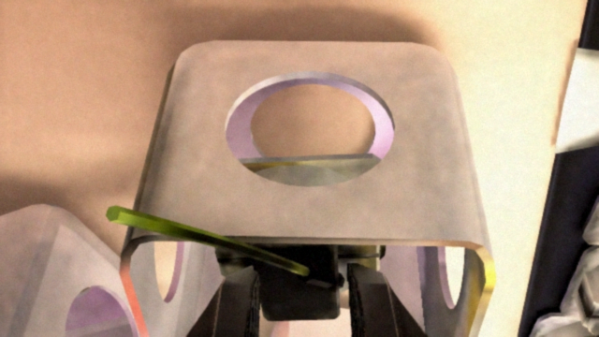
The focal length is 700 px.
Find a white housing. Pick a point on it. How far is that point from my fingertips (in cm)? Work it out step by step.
Where the fingertips would meet: pixel (298, 282), depth: about 19.5 cm
White housing: pixel (225, 195), depth: about 14.8 cm
Ahead = object depth - fingertip depth = 14.8 - 19.5 = -4.7 cm
Right of the fingertips: about -1.6 cm
Down from the fingertips: about -2.6 cm
Distance = sqrt(ahead^2 + right^2 + down^2) = sqrt((-4.7)^2 + (-1.6)^2 + (-2.6)^2) = 5.6 cm
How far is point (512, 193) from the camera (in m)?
0.244
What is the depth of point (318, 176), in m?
0.184
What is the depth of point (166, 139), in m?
0.162
